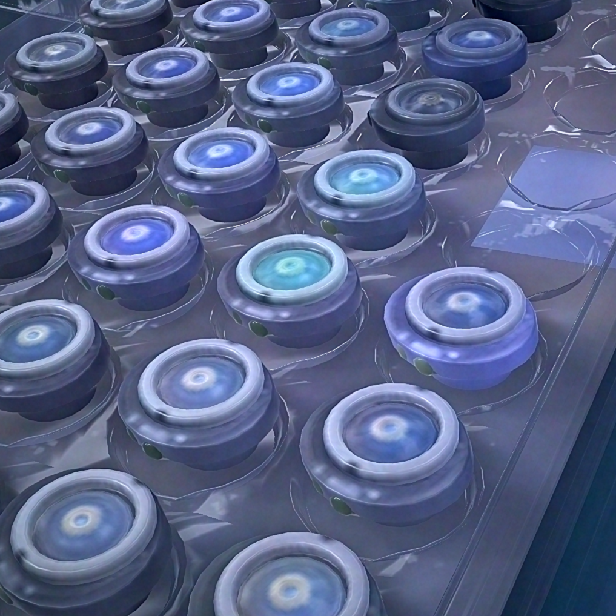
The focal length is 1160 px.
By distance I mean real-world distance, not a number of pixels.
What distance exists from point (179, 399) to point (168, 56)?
0.193 metres

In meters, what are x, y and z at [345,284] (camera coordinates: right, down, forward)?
(0.010, -0.006, 0.305)

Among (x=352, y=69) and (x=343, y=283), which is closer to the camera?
(x=343, y=283)

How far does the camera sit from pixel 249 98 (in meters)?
0.393

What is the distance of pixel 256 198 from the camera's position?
0.354m

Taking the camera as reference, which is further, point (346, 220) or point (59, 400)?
point (346, 220)

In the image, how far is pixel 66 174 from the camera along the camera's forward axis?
14.59 inches

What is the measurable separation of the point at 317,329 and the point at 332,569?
0.272 feet

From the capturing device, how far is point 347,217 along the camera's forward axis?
33.1cm

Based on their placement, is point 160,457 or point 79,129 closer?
point 160,457

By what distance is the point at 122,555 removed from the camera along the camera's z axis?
0.233 m

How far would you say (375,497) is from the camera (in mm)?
243

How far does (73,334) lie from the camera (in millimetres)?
296

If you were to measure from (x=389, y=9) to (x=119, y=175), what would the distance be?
138 mm

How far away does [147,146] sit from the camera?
0.383m

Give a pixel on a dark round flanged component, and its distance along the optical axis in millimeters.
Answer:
(56,71), 425 millimeters

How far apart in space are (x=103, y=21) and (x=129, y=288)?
0.183 m

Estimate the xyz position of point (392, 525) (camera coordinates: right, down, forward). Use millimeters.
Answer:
(19, 48, 258)
